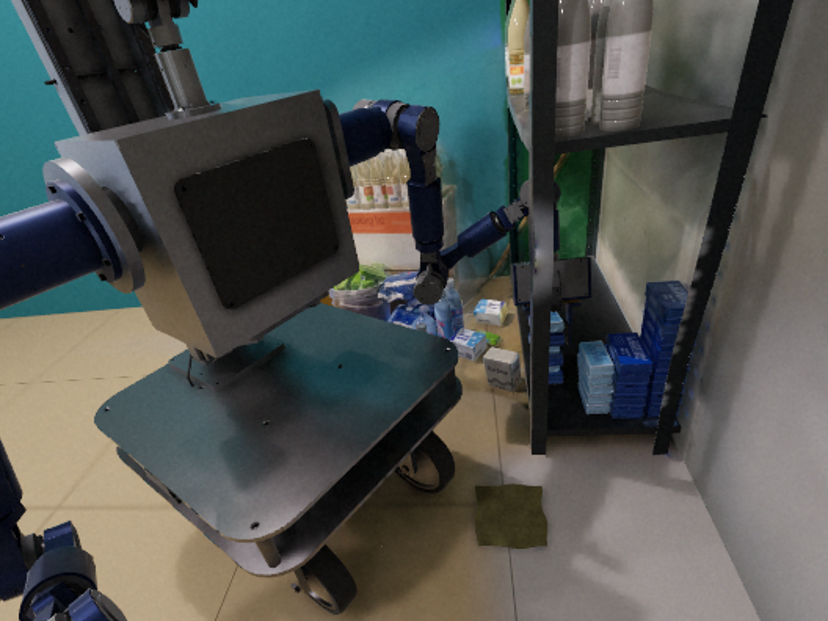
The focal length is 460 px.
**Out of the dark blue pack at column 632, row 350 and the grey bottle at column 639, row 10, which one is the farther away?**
The dark blue pack.

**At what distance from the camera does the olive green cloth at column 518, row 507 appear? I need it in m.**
0.980 metres.

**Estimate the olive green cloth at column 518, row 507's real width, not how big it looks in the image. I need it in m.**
0.144 metres.

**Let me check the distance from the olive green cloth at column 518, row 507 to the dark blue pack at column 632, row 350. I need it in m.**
0.412 metres.

